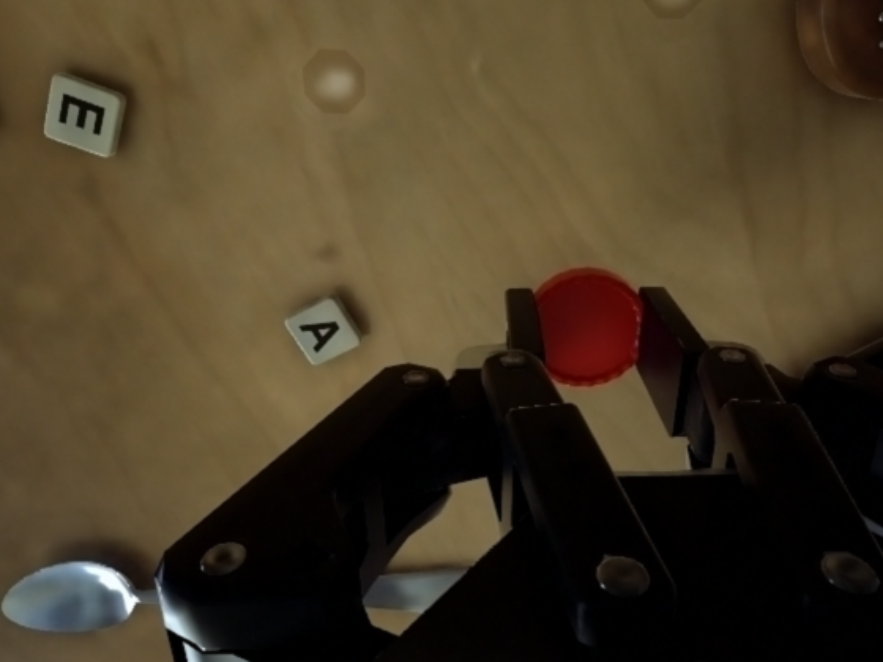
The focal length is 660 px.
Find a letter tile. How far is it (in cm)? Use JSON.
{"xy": [330, 333], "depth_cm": 21.4}
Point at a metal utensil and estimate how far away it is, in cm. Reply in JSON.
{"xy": [81, 593], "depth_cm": 24.8}
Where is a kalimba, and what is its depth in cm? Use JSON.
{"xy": [872, 37], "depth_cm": 17.7}
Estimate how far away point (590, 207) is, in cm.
20.7
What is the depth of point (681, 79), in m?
0.195
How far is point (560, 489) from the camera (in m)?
0.086
